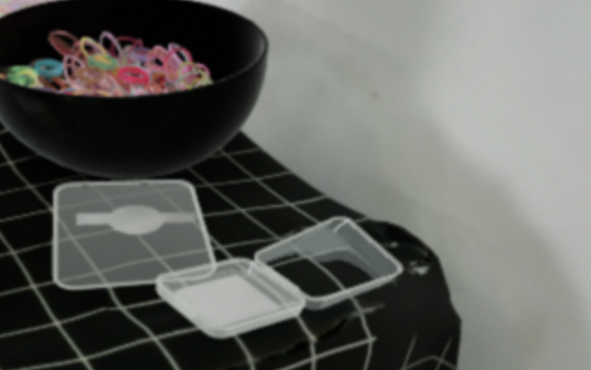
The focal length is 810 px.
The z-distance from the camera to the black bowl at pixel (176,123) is 44.7 centimeters.
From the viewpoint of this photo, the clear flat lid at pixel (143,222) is 45.8 centimeters away.
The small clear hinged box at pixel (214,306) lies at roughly 37.1 centimeters from the camera.
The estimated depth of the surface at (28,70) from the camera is 51.2 centimeters.
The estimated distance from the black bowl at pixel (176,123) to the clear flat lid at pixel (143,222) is 5.9 centimeters.
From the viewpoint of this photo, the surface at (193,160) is 48.5 centimeters away.
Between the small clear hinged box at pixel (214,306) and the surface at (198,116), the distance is 12.5 centimeters.
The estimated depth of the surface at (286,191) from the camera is 51.6 centimeters.
